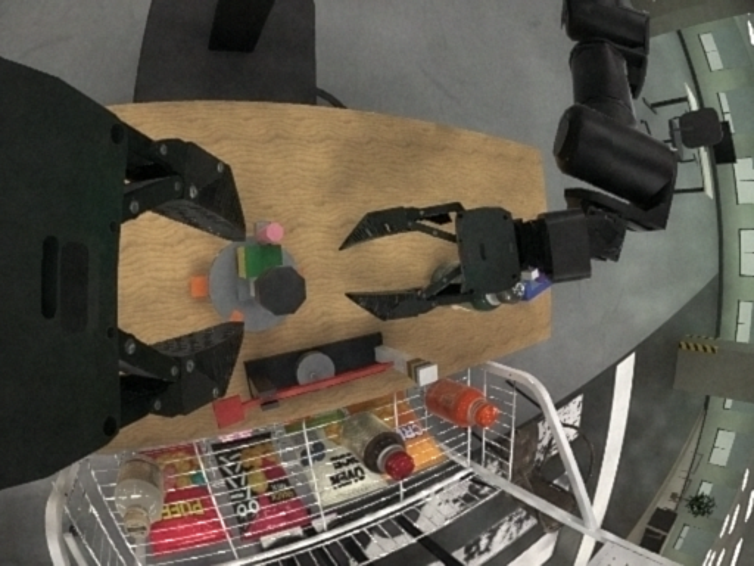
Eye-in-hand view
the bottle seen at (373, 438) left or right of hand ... Right.
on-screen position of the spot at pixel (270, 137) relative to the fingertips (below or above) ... Above.
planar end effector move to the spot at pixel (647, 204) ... 33.8 cm to the right, 7.8 cm up.
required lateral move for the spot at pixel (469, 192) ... Right.
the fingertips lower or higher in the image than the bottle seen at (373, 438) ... Higher.
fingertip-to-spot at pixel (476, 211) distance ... 21.1 cm.
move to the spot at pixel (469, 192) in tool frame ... 19.8 cm to the right, 14.4 cm up, 34.4 cm forward.
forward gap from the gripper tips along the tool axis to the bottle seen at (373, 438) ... 25.6 cm.
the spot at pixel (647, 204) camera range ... 27.4 cm.
